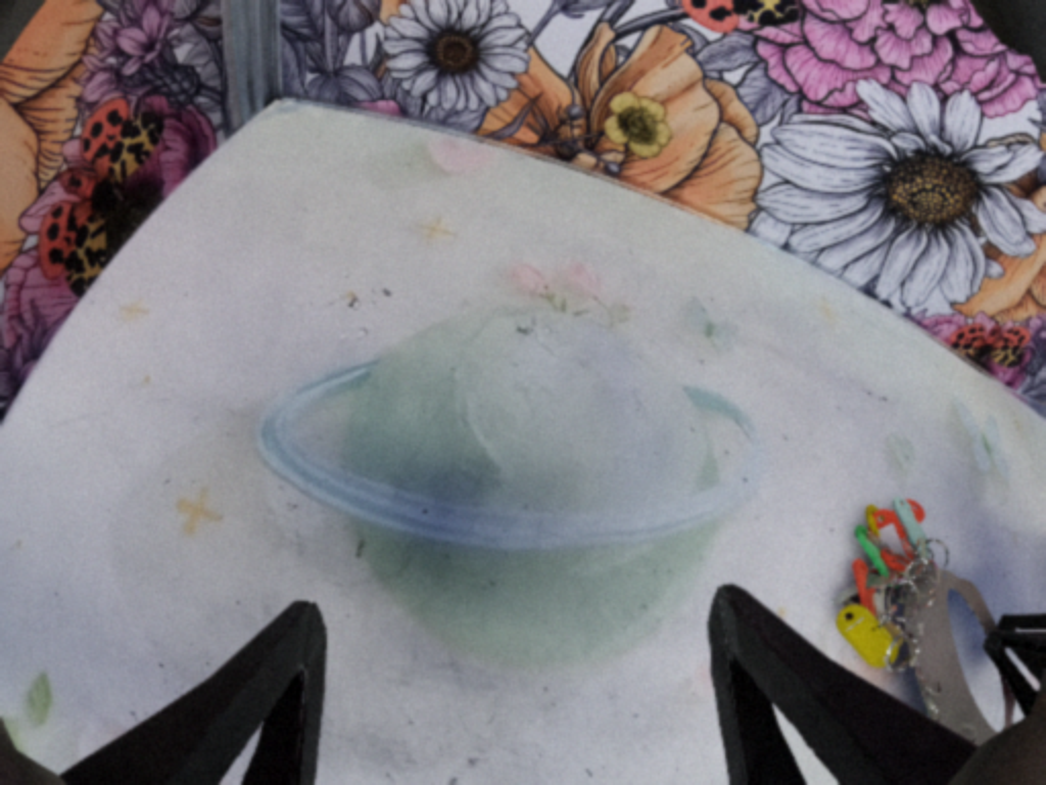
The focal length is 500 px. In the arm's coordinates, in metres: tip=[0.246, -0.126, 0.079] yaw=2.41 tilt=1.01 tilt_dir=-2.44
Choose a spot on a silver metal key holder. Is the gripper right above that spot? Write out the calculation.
Silver metal key holder: pixel (875, 642)
Where the gripper would land: (458, 642)
Gap right in the picture ≈ 0.227 m
Gap up in the picture ≈ -0.030 m
Picture right, in the arm's axes = (cos(yaw), sin(yaw)) = (cos(2.41), sin(2.41)) = (-0.744, 0.668)
Picture up, in the arm's axes = (-sin(yaw), cos(yaw)) = (-0.668, -0.744)
Move = gap right × picture right + gap up × picture up = 0.227 × (-0.744, 0.668) + (-0.030) × (-0.668, -0.744) = (-0.149, 0.174) m
Goal = tip + move = (0.246, -0.126) + (-0.149, 0.174) = (0.097, 0.048) m
Distance to move = √((-0.149)² + 0.174²) = 0.229 m
Lined up (within 0.02 m)? 0.229 ≥ 0.02, so no
